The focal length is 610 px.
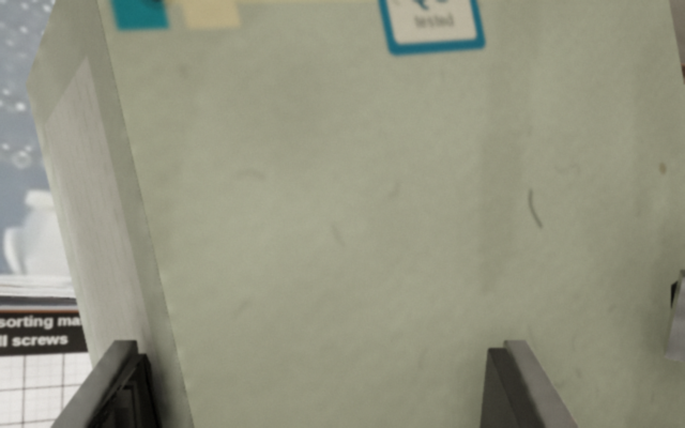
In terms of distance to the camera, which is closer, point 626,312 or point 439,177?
point 439,177

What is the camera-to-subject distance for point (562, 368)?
0.451ft

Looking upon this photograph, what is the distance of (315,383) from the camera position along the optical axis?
10.4 cm

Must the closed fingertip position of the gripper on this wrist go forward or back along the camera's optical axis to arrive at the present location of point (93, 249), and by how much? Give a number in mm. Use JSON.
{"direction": "forward", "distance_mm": 23}

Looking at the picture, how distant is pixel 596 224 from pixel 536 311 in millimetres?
30

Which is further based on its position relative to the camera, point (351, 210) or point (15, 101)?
point (15, 101)

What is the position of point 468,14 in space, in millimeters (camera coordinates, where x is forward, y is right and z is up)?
(130, 27, 42)

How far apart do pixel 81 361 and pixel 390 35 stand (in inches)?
9.74

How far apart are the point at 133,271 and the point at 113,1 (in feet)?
0.143

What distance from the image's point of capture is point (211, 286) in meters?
0.096

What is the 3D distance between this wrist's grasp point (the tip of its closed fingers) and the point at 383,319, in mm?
17

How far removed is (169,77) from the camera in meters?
0.094

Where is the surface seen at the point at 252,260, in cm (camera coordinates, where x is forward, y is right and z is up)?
(9.9, -1.5, -0.8)

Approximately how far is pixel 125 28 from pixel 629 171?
12.6 cm

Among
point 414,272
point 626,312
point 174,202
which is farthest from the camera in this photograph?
point 626,312

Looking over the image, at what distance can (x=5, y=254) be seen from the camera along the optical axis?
0.794ft

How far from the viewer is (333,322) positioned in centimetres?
10.7

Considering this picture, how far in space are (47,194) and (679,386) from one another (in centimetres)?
23.8

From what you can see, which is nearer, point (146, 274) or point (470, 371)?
point (146, 274)

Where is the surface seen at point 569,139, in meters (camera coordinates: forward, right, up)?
(0.145, 0.054, 0.018)

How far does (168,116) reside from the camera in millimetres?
94

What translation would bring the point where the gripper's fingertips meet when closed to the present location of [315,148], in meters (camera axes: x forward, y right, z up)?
(0.000, -0.001, 0.043)

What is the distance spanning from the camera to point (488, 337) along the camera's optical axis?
12.6 cm

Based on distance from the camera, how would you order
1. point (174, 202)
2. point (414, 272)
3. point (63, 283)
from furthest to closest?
point (63, 283), point (414, 272), point (174, 202)

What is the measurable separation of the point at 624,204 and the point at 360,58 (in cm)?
8.3

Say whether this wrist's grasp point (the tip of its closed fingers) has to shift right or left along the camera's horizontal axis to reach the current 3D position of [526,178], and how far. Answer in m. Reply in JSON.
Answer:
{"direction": "right", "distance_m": 0.045}

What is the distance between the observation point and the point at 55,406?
28.6cm
